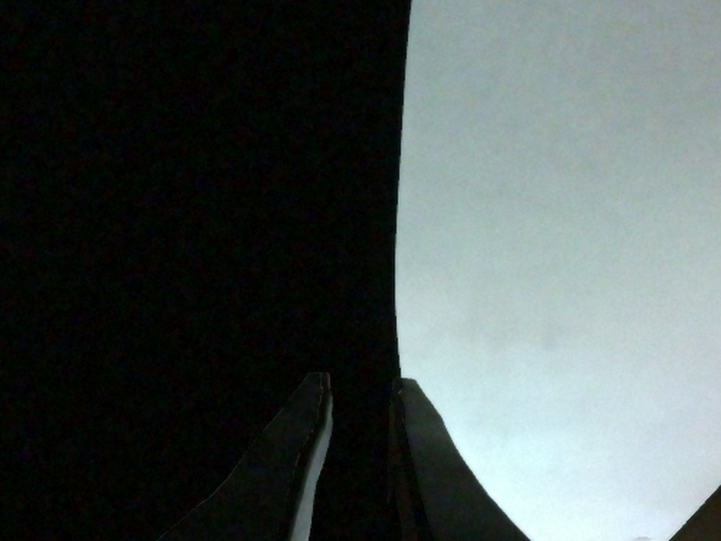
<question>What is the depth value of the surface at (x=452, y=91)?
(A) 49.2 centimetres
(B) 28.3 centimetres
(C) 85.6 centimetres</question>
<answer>(B) 28.3 centimetres</answer>
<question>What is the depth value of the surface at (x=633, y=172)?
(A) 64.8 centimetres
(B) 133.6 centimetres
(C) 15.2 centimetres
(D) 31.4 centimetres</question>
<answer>(D) 31.4 centimetres</answer>
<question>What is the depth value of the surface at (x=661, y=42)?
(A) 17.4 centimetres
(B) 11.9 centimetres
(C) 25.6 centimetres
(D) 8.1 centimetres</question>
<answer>(C) 25.6 centimetres</answer>
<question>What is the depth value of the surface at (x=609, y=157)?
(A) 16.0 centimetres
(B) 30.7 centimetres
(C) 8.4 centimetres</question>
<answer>(B) 30.7 centimetres</answer>
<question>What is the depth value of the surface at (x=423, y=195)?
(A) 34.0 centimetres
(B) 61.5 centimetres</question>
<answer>(A) 34.0 centimetres</answer>
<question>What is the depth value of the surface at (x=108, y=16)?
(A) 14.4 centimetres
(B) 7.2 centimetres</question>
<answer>(A) 14.4 centimetres</answer>
